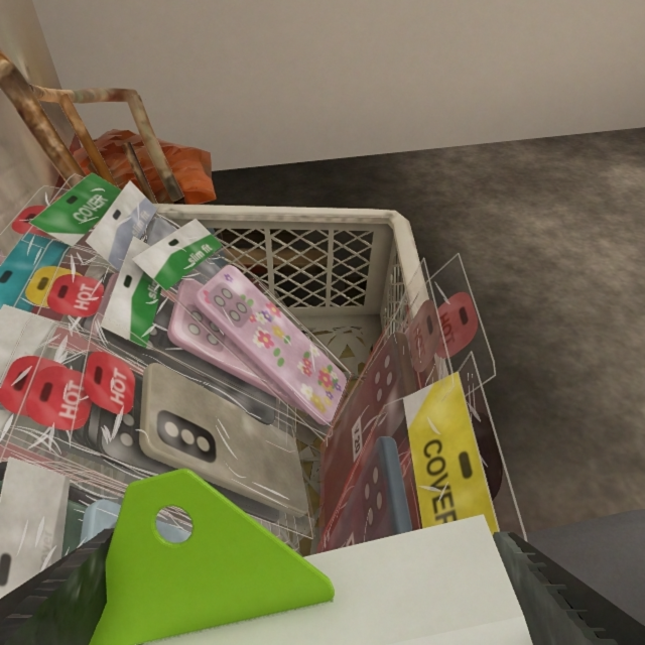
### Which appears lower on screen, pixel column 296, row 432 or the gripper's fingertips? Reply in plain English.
The gripper's fingertips are lower in the shot.

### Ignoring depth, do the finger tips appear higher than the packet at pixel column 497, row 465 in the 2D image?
No.

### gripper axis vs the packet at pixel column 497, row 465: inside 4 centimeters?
No.

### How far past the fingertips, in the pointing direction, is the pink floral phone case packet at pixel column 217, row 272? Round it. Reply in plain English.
Moving straight along its axis, the tool tip reaches the level of the pink floral phone case packet at pixel column 217, row 272 after 38 centimeters.

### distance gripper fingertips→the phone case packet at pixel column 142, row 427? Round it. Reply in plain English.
Right now, the phone case packet at pixel column 142, row 427 is 26 centimeters from the gripper tips.

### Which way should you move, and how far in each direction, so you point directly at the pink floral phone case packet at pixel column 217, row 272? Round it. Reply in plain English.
For the TCP to aim directly at the pink floral phone case packet at pixel column 217, row 272, the required in-plane correction is 9 centimeters left and 0 centimeters up.

